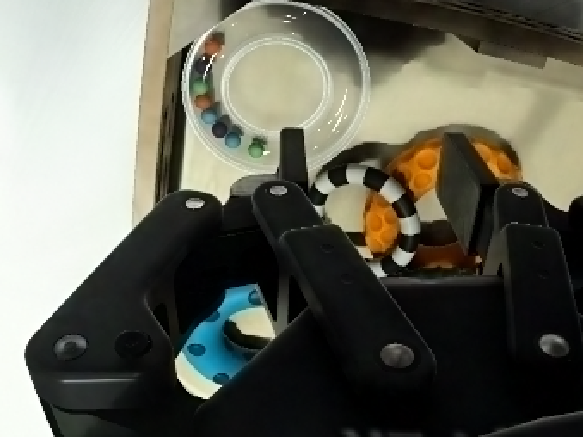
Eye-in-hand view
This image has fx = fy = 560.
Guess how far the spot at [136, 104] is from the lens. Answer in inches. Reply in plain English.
The range from the camera to the spot at [136, 104] is 10.1 inches.
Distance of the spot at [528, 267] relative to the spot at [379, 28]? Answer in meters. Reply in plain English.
The 3D distance between the spot at [379, 28] and the spot at [528, 267] comes to 0.174 meters.
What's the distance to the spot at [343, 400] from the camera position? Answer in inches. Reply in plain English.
Along the camera's viewing axis, the spot at [343, 400] is 3.1 inches out.
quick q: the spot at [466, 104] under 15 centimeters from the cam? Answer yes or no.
No.
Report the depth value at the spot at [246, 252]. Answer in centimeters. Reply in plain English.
The spot at [246, 252] sits 12.4 centimeters from the camera.
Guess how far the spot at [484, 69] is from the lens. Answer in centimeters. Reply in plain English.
The spot at [484, 69] lies at roughly 25.3 centimeters from the camera.
